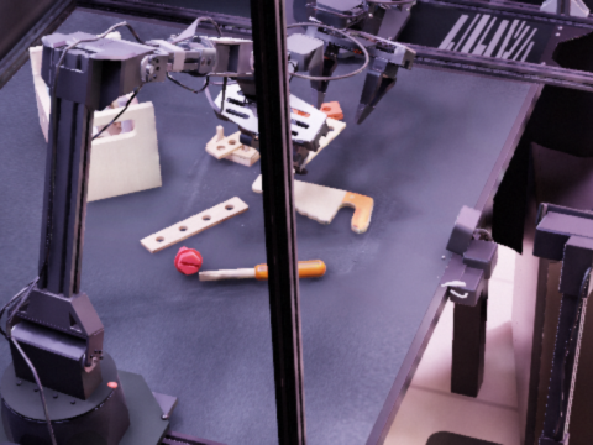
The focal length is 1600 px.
Which is farther away in this picture, the light wooden strip at pixel (177,235) or the spot at (137,432)? Answer: the light wooden strip at pixel (177,235)
Which lies at the greater depth: the spot at (437,22) or the spot at (241,236)? Answer: the spot at (437,22)
The spot at (509,3) and the spot at (371,29): which of them is farther from the lens? Answer: the spot at (509,3)
Tell me how far into the scene the wooden toy saw at pixel (319,208) sits, measured from the camera. Answer: roughly 2.08 m
Looking at this photo, what's the depth of the orange handled screwdriver at pixel (257,271)? Answer: roughly 1.97 m
Estimate how far from the lens the spot at (50,199) is. Answer: roughly 1.61 m
